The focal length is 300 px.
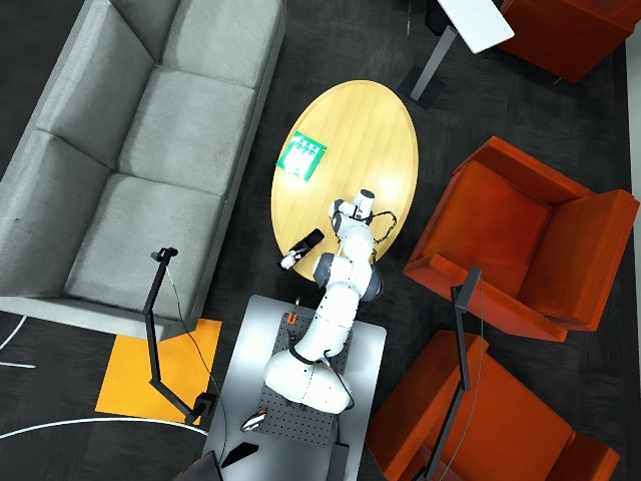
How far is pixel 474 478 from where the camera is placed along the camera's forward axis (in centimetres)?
148.3

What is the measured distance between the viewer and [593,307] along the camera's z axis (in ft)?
4.249

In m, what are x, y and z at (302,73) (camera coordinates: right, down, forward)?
(-0.133, -1.292, 2.349)

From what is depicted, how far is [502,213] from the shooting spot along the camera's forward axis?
1.748 m

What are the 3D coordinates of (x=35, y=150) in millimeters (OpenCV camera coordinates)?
(-1185, -374, 1310)

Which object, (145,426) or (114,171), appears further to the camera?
(145,426)

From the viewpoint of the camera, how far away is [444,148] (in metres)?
2.292

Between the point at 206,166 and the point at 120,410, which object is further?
the point at 120,410

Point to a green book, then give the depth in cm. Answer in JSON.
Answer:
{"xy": [308, 157], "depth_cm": 162.5}

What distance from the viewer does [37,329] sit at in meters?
1.922

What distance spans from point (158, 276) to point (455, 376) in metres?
1.339

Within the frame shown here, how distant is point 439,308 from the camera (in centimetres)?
206.3

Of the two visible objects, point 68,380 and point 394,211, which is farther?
point 68,380

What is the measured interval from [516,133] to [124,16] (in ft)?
8.793

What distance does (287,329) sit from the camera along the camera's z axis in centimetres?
125.5

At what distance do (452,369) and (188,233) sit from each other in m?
1.497

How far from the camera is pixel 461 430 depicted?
4.989 feet

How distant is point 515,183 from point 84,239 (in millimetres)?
2437

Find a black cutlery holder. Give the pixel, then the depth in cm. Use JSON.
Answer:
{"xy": [315, 237], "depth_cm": 153.3}
